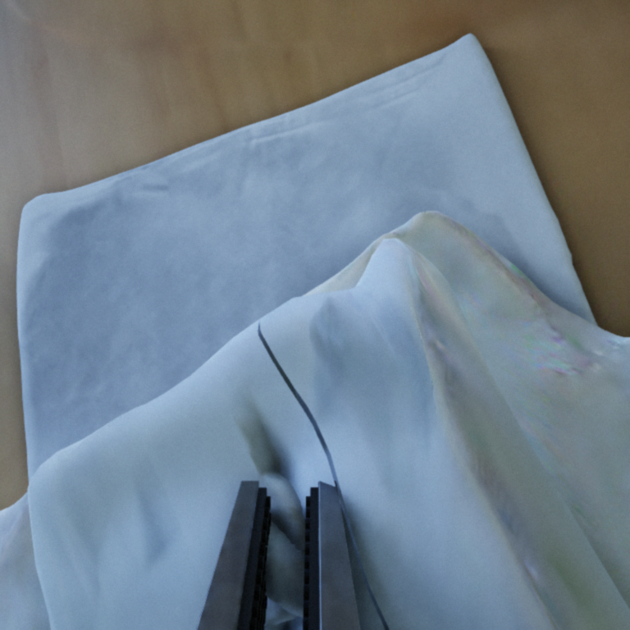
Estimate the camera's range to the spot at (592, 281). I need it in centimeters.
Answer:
I'd estimate 32.8 centimeters.
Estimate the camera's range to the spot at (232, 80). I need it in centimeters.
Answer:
I'd estimate 42.3 centimeters.
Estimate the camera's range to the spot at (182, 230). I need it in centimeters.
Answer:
I'd estimate 38.7 centimeters.
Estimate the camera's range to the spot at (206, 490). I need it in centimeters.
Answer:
I'd estimate 15.3 centimeters.
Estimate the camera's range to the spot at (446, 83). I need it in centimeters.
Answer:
I'd estimate 36.9 centimeters.
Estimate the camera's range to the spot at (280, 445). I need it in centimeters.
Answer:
I'd estimate 14.8 centimeters.
